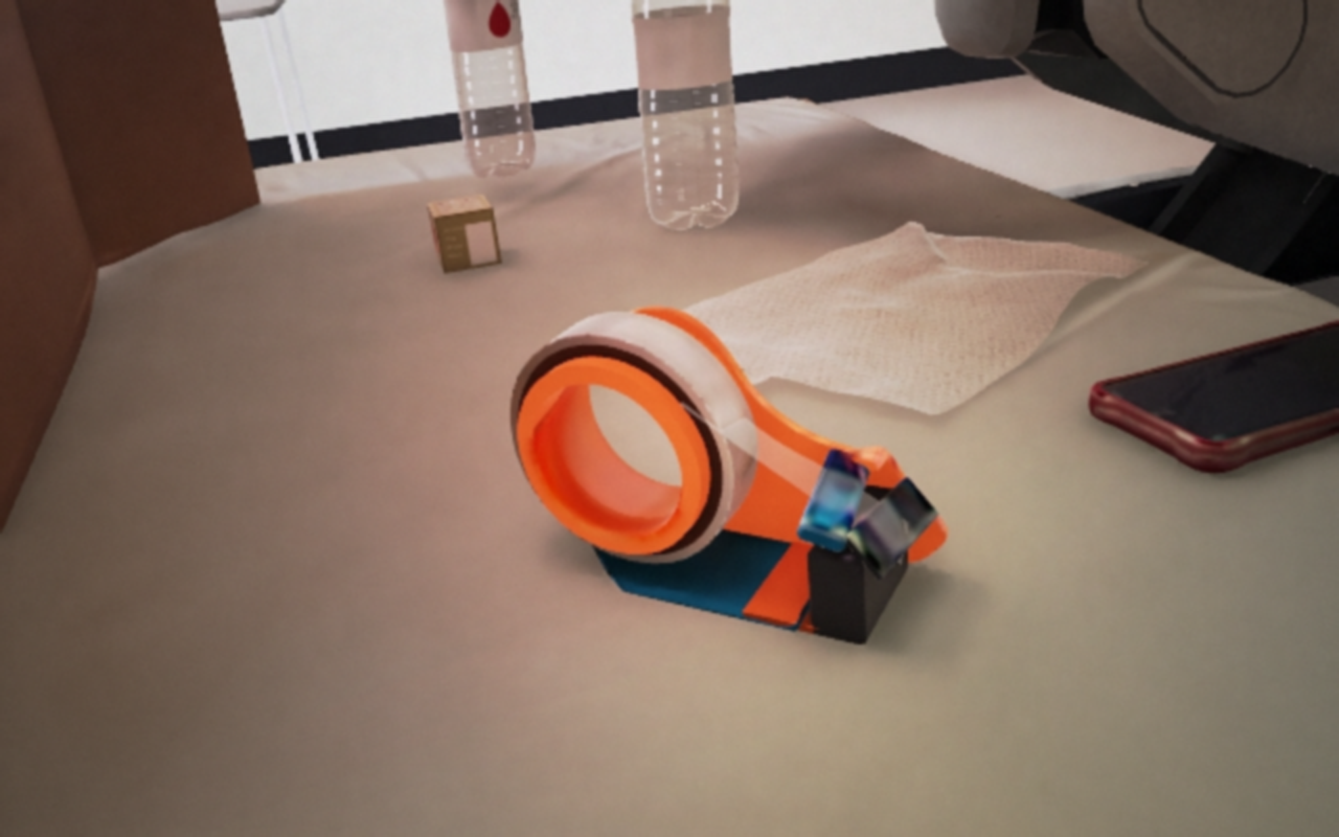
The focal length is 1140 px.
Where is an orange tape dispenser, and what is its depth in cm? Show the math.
Location: (768, 534)
Edge pixels: (525, 362), (884, 609)
Size in pixels = √((884 − 525)² + (609 − 362)²) = 436 px
True size ≈ 15.6 cm
Depth = focal length × true size / size in pixels = 1140 × 15.6 / 436 = 40.8 cm
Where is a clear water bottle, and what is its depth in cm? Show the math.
Location: (674, 101)
Edge pixels: (640, 116), (733, 110)
Size in pixels = √((733 − 640)² + (116 − 110)²) = 93 px
True size ≈ 6.8 cm
Depth = focal length × true size / size in pixels = 1140 × 6.8 / 93 = 83.4 cm
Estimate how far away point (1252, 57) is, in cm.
83.3
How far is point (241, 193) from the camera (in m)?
1.039
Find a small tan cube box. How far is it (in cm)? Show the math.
Location: (473, 224)
Edge pixels: (458, 199), (470, 267)
Size in pixels = √((470 − 458)² + (267 − 199)²) = 69 px
True size ≈ 5.2 cm
Depth = focal length × true size / size in pixels = 1140 × 5.2 / 69 = 85.9 cm
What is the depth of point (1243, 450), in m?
0.465
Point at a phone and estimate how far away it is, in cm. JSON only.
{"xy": [1258, 381], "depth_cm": 51.7}
